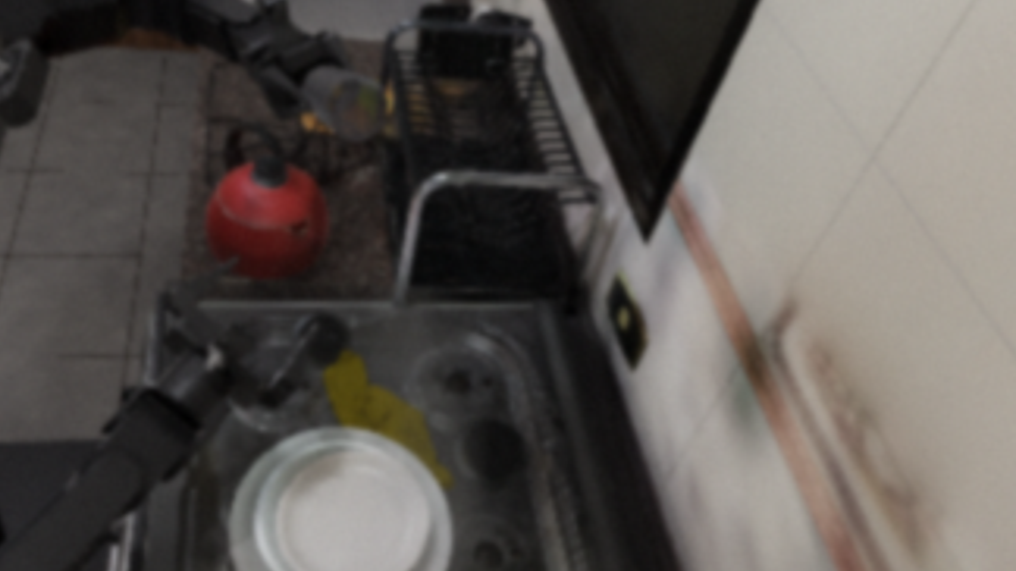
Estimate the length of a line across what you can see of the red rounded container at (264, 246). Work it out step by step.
True span ≈ 18.3 cm
Edge pixels: (204, 230), (328, 237)
Span in pixels = √((328 − 204)² + (237 − 230)²) = 124 px
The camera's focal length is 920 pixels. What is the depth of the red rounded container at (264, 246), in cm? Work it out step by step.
Distance = focal length × true span / span in pixels = 920 × 18.3 / 124 = 135.8 cm
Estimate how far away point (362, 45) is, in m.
1.891
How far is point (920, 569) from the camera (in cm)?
72.7
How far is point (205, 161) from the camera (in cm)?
156.1
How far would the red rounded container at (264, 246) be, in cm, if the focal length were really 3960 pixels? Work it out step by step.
Distance = focal length × true span / span in pixels = 3960 × 18.3 / 124 = 584.4 cm
